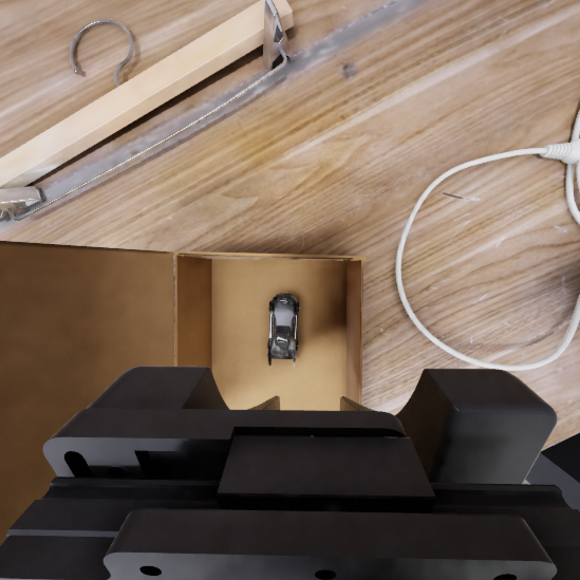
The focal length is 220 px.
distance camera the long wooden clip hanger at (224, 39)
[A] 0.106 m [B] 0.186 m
B
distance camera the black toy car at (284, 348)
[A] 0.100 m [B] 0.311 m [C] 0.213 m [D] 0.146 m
C
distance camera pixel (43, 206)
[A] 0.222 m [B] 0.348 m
A
